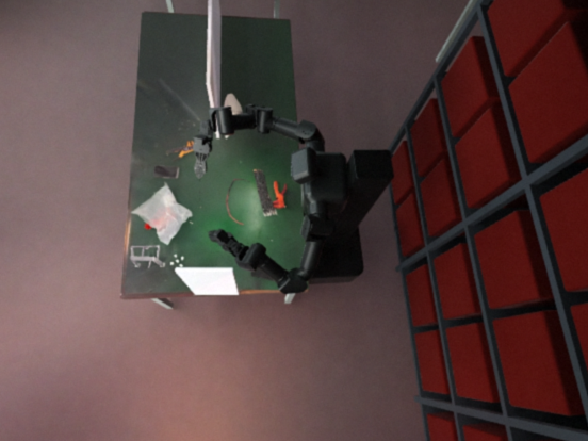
The range from the camera to the translucent plastic bag at pixel [162, 218] is 195 centimeters.
Comparing the spot at [500, 244] and the spot at [467, 249], the smaller distance from the camera belongs to the spot at [500, 244].
When the spot at [442, 172] and the spot at [353, 194] are compared by distance to the camera, the closer is the spot at [353, 194].
From the lens, the spot at [483, 19] is about 180 centimeters away.
